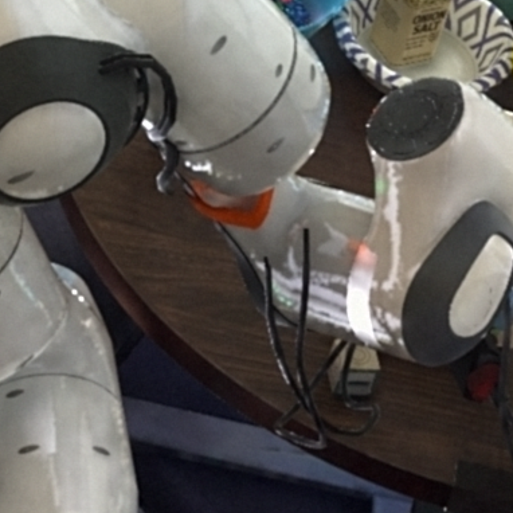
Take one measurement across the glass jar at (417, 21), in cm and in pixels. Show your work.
True size ≈ 5.5 cm
Endpoints: (377, 8), (441, 30)
Apparent size = √((441 − 377)² + (30 − 8)²) = 68 px
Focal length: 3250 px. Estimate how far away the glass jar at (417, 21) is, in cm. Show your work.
Distance = focal length × true size ÷ apparent size = 3250 × 5.5 ÷ 68 = 262.9 cm
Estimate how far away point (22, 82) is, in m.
1.774
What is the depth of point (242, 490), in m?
2.839
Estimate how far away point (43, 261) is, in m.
1.969
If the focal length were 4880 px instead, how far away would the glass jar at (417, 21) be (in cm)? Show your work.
Distance = focal length × true size ÷ apparent size = 4880 × 5.5 ÷ 68 = 394.7 cm
